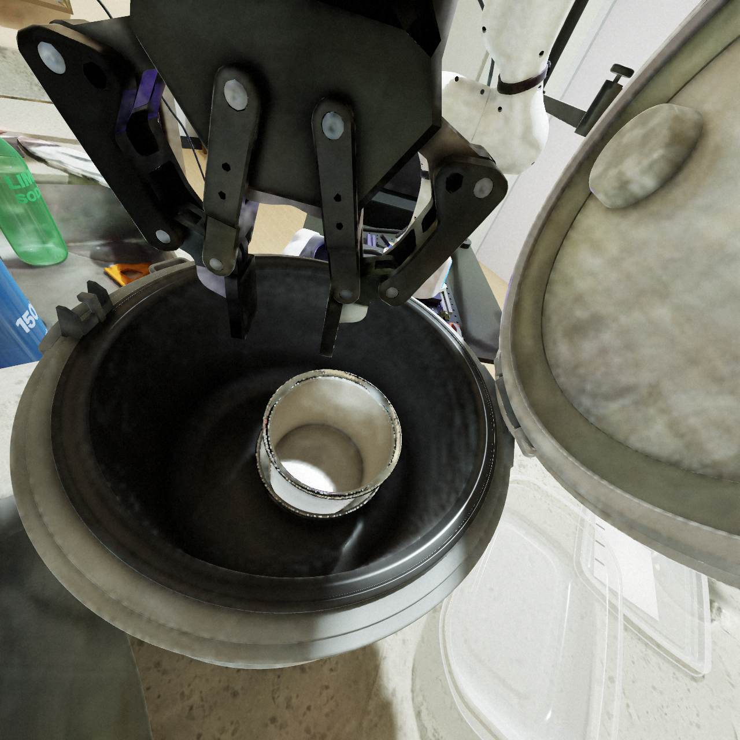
please estimate depth for the metal cup at pixel (351, 432)
Answer in mm.
approximately 309 millimeters
what is distance of the surface at (661, 336) to the camera
Answer in mm.
approximately 136 millimeters
Estimate how far from the lens the surface at (17, 665) is. Answer in mm.
approximately 218 millimeters
How much extra depth does the surface at (22, 739) have over the surface at (723, 369), in mm?
approximately 86 millimeters
From the camera's point of view, is the surface at (181, 674) more than 600 millimeters away?
no
What's the distance from my viewpoint to the surface at (439, 318), in mm?
approximately 267 millimeters
Camera-to-surface at (625, 720) range, in mm?
approximately 289 millimeters
